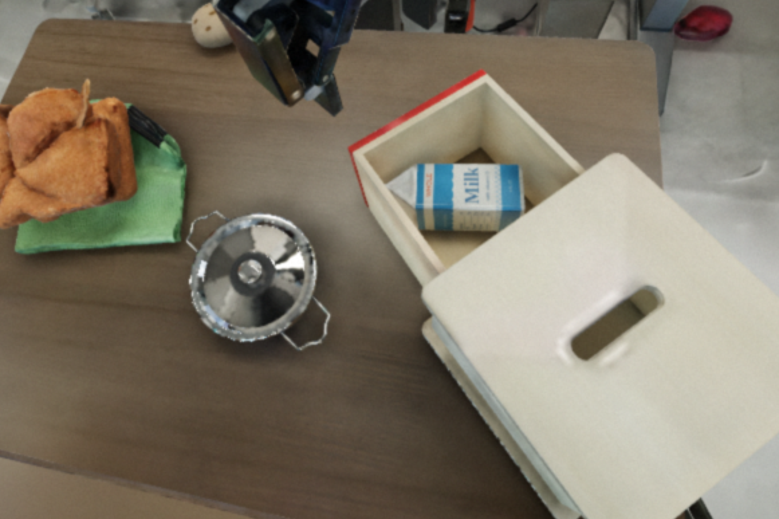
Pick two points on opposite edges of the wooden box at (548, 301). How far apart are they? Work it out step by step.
Physical span ≈ 18.3 cm
Opposite edges: (454, 379), (674, 199)
Span in pixels = sqrt((674 - 454)^2 + (379 - 199)^2) = 284 px
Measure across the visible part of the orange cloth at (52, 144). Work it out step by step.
Physical span ≈ 10.3 cm
Opposite edges: (44, 88), (64, 213)
Span in pixels = sqrt((64 - 44)^2 + (213 - 88)^2) = 127 px
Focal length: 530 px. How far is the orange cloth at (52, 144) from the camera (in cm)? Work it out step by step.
Depth = focal length * physical span / span in pixels = 530 * 10.3 / 127 = 43.0 cm
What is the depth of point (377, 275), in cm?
42.3
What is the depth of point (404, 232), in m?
0.351
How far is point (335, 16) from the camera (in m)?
0.243
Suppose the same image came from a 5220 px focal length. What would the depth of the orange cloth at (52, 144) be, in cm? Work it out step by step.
Depth = focal length * physical span / span in pixels = 5220 * 10.3 / 127 = 423.4 cm
